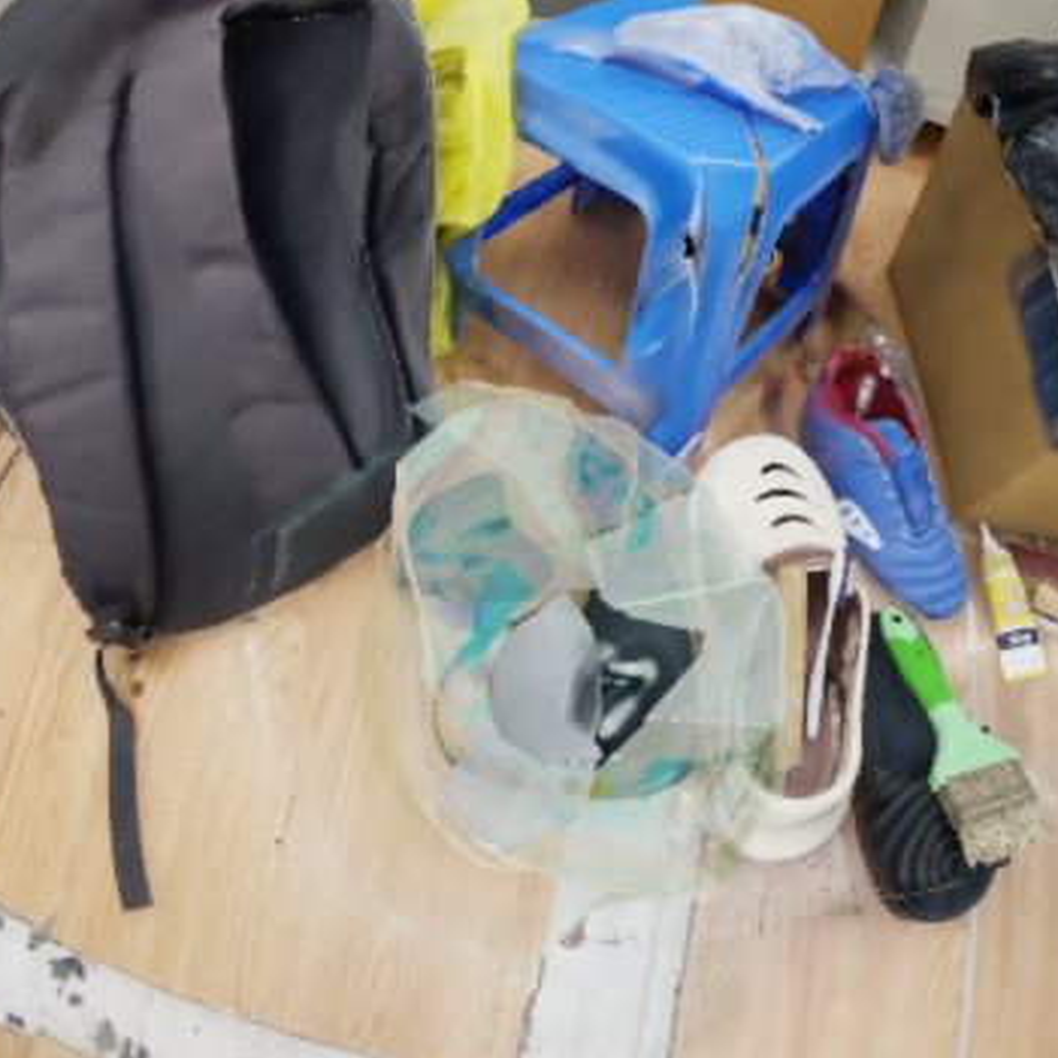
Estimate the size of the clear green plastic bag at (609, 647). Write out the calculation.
Real size ~ 23.2 cm
Edges: (366, 600), (785, 682)
Size in the image = sqrt((785 - 366)**2 + (682 - 600)**2) = 427 px
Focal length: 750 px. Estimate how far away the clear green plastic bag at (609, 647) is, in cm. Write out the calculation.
Distance = focal length * real size / size in the image = 750 * 23.2 / 427 = 40.7 cm
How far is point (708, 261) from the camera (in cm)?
41.6
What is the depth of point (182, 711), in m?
0.468
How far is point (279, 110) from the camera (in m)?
0.288
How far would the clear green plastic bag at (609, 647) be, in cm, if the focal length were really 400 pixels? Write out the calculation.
Distance = focal length * real size / size in the image = 400 * 23.2 / 427 = 21.7 cm
